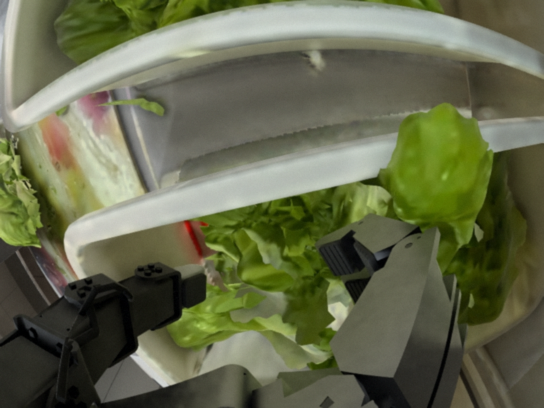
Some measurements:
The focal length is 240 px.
Prompt: Out of the spot at (81, 32) and the spot at (119, 119), which one is the farther away?
Response: The spot at (119, 119).

Prompt: Farther one, the green lettuce leaf at (486, 275) or the small green shred at (151, 107)?
Response: The small green shred.

Prompt: Check which of the spot at (173, 19) and the spot at (396, 286) is farther from the camera.
Response: The spot at (173, 19).

Prompt: Depth of the spot at (494, 227) from the viewer?
Response: About 10.8 cm.

Prompt: Work out how far the spot at (64, 281) is from the camera's viewpoint.
Response: About 26.5 cm.

Prompt: Find the depth of the spot at (102, 201).
Response: About 20.7 cm.

